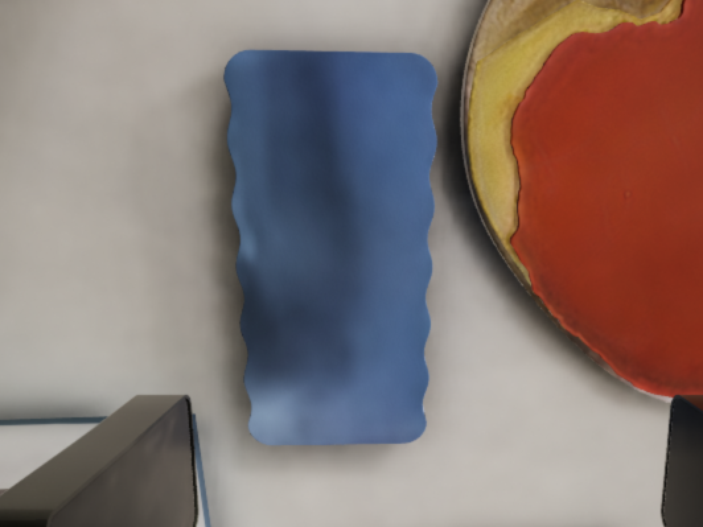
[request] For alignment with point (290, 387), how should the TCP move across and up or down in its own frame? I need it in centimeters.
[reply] left by 3.5 cm, down by 1.4 cm
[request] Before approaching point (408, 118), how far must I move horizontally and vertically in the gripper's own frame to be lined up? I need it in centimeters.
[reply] left by 0.2 cm, up by 5.8 cm
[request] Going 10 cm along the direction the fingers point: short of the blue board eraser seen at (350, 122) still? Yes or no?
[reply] no
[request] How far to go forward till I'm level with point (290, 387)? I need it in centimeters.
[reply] approx. 6.8 cm
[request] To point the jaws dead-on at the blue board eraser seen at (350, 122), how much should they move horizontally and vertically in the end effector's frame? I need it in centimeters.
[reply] left by 1.6 cm, up by 5.7 cm
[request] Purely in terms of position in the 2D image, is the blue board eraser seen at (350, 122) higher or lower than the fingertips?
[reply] higher
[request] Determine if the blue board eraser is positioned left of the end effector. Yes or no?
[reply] yes
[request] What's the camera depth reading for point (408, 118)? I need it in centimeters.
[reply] approx. 14.9 cm
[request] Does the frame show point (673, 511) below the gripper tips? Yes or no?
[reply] yes
